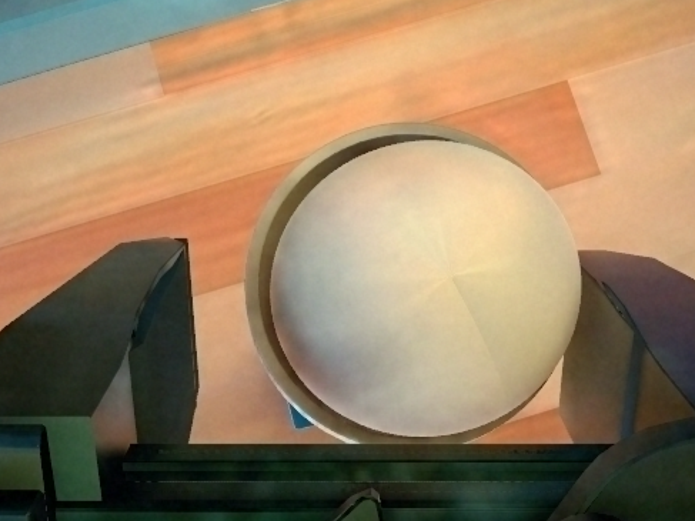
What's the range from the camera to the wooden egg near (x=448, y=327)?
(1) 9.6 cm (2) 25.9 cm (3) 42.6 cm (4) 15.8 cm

1

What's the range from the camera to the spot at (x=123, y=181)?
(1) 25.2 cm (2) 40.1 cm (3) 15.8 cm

1

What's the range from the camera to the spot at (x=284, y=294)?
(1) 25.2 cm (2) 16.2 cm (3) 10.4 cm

3

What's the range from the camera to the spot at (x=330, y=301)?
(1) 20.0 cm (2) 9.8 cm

2

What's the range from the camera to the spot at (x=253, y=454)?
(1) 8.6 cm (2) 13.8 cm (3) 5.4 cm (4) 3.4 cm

1

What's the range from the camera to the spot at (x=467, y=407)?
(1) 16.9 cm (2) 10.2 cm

2

